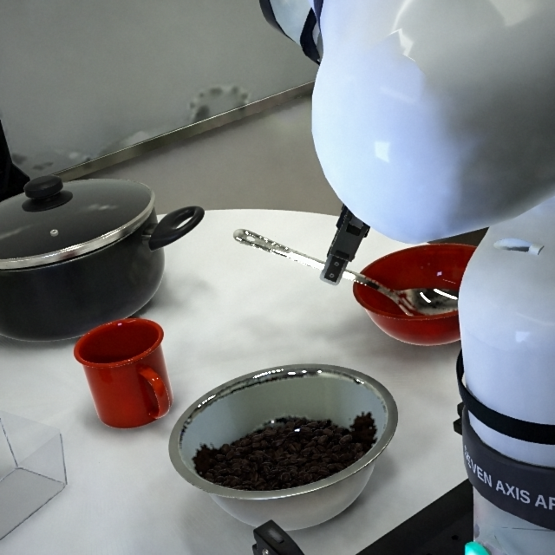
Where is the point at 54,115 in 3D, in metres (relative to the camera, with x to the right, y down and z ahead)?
(-0.415, -0.300, 2.371)

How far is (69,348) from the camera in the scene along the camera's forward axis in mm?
1457

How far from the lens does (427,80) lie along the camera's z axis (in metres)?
0.513

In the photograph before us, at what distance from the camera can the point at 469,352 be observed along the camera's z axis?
0.659 metres

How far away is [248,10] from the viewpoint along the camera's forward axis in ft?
8.215

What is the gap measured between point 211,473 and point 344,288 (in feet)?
1.317

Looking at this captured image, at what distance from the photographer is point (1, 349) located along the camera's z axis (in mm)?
1484

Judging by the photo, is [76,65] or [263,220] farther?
[76,65]

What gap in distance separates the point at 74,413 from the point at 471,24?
0.888 meters

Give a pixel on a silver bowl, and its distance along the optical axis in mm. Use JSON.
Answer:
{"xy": [190, 443], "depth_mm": 1127}

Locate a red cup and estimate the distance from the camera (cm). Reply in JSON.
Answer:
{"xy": [127, 389], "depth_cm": 125.8}

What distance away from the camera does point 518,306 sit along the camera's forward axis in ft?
2.049

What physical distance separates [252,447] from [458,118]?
69.3 cm

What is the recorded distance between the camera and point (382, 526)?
42.63 inches

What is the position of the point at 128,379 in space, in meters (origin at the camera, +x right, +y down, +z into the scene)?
(-0.146, 0.100, 1.253)

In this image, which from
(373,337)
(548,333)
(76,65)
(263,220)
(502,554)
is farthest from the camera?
(76,65)

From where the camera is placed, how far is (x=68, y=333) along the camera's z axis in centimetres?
145.5

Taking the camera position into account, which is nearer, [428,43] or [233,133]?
[428,43]

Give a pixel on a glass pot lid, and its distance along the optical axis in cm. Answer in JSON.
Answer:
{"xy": [50, 218], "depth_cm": 145.4}

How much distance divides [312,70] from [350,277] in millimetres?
1338
